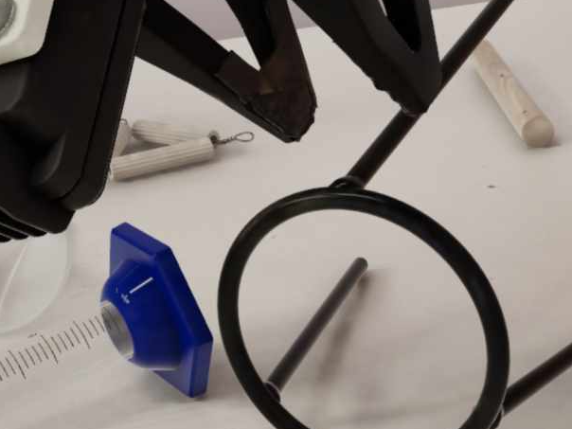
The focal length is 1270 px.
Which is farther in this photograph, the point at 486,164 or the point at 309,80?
the point at 486,164

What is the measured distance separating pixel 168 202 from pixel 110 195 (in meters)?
0.032

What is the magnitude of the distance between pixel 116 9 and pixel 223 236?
11.13 inches

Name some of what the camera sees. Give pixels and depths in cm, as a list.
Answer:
- light beige cylinder [511, 100]: 60.8 cm
- clear graduated cylinder [137, 287]: 38.0 cm
- black tripod stand [495, 335]: 31.0 cm
- white clay triangle [184, 151]: 60.1 cm

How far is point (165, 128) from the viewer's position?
0.632 metres

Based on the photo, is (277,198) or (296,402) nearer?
(296,402)

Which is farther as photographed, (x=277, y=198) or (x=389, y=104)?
(x=389, y=104)

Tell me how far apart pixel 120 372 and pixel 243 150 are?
224mm

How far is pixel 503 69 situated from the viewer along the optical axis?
25.74 inches

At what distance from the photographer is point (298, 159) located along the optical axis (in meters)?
0.600

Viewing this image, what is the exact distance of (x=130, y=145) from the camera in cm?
64.7

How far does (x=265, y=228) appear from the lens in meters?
0.330

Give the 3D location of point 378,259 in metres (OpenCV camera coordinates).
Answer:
(0.035, 0.017, 0.482)

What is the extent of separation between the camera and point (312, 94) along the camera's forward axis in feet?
1.123

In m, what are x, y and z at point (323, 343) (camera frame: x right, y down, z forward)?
(0.012, 0.043, 0.421)

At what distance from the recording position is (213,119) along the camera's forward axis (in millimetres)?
674

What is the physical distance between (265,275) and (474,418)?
168 mm

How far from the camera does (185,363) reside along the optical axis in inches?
15.12
